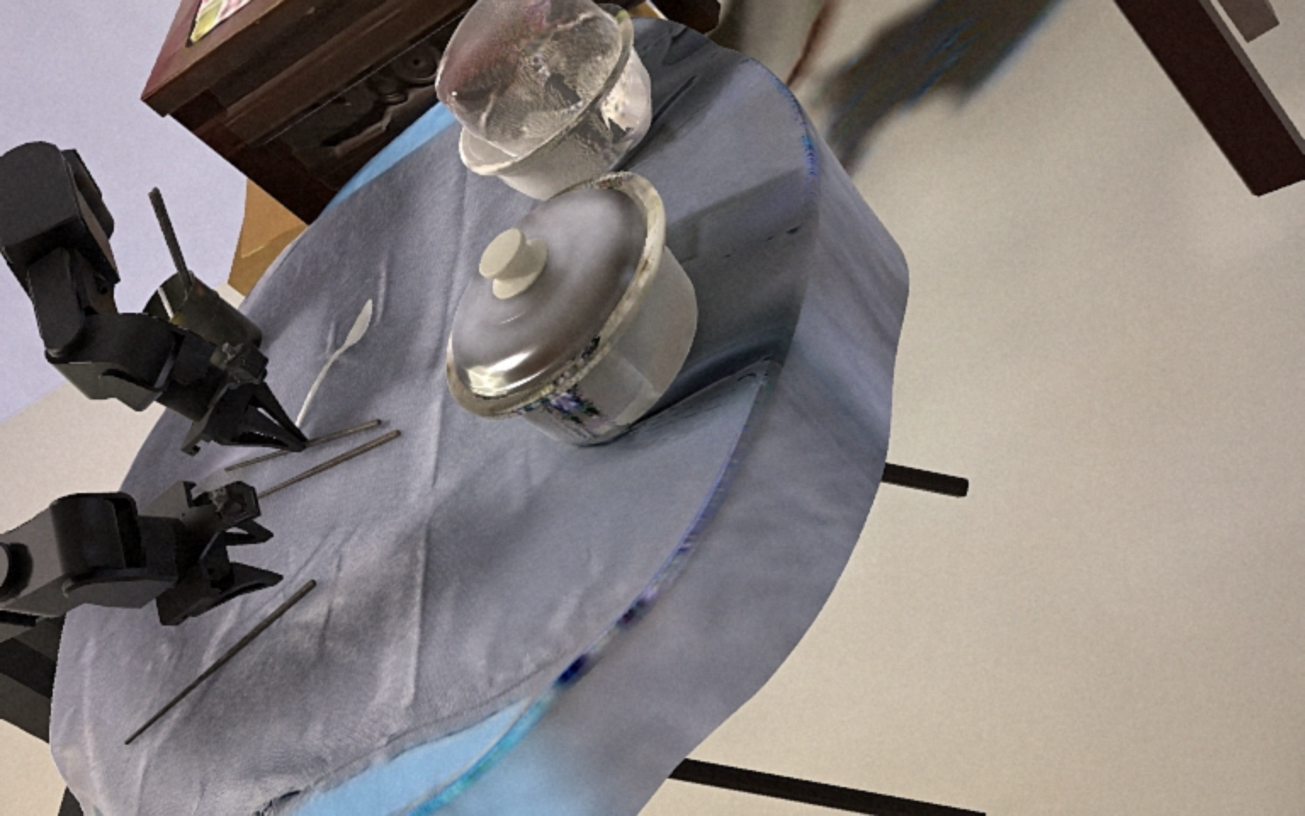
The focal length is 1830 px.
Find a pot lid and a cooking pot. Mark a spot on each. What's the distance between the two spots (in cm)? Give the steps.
Pot lid: pixel (542, 323), depth: about 136.5 cm
Cooking pot: pixel (624, 364), depth: about 138.1 cm
Gap across the image: about 6.8 cm
Depth gap = 138.1 - 136.5 = 1.6 cm
Straight-line distance = sqrt(gap across the image^2 + depth gap^2) = sqrt(6.8^2 + 1.6^2) = 7.0 cm
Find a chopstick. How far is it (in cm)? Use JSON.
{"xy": [303, 476], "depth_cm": 173.1}
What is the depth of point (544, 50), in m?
1.585
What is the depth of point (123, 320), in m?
1.689
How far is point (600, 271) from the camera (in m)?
1.361
